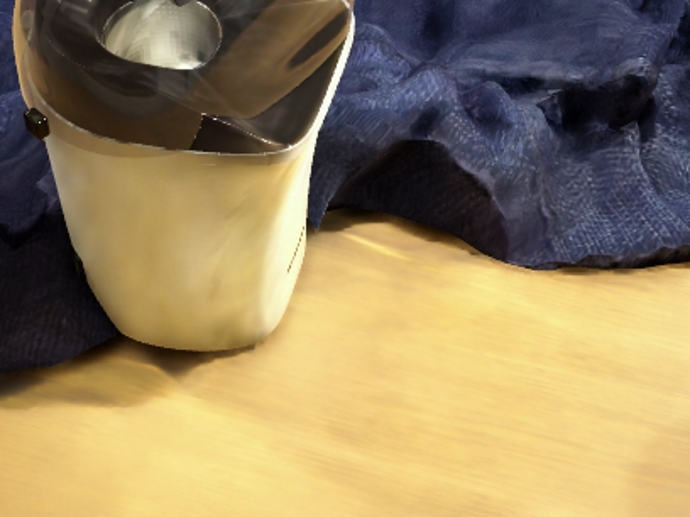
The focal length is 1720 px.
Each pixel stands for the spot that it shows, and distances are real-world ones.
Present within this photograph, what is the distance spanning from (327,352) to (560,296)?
14.5 cm

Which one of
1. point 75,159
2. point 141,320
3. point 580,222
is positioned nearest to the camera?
point 75,159

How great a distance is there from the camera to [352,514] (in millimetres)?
930

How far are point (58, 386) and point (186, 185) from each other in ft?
0.597

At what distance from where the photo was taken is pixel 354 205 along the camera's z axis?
1.057 m

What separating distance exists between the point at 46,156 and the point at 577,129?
0.329 metres

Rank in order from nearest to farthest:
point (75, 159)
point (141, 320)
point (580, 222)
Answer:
point (75, 159)
point (141, 320)
point (580, 222)

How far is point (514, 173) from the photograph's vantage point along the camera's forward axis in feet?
3.345

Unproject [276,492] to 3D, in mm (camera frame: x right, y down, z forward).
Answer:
(-37, 128, 938)

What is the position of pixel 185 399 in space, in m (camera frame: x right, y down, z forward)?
(-0.091, 0.080, 0.976)

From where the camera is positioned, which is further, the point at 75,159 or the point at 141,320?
the point at 141,320

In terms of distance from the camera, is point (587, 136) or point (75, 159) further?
point (587, 136)

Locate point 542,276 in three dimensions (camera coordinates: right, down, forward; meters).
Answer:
(0.119, 0.011, 1.034)

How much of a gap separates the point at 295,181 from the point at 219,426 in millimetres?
157

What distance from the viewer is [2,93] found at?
1.046 meters

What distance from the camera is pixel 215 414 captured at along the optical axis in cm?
96.9

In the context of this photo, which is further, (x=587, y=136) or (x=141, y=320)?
(x=587, y=136)

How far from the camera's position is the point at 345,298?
3.353 ft

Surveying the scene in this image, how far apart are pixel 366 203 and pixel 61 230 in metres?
0.196

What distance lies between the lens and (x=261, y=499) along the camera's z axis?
0.935m

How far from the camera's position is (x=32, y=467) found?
3.105ft

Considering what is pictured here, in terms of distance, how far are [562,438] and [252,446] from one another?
17.3cm

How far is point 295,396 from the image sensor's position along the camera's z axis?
978 mm
